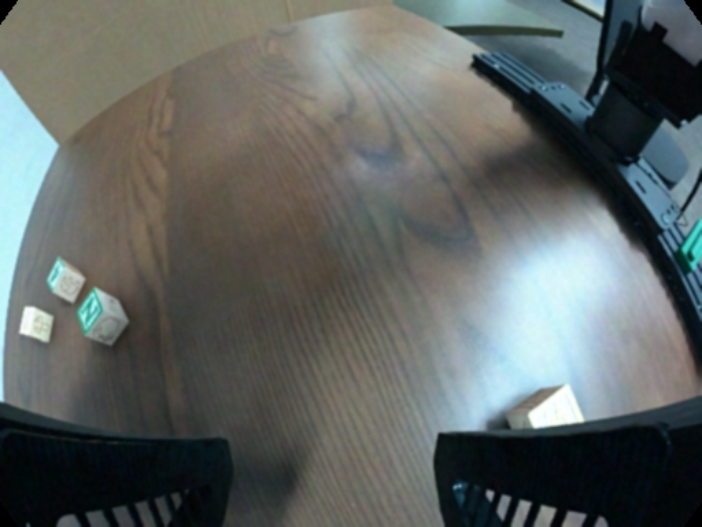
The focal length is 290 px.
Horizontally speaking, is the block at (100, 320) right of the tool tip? no
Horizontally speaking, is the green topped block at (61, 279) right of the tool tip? no
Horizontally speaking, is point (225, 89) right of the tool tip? no
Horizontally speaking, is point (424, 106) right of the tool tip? yes
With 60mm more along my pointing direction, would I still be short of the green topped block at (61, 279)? yes
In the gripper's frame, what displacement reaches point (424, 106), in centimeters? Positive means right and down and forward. 7.9, -23.9, 16.5
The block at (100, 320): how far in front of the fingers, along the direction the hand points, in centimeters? 9.3
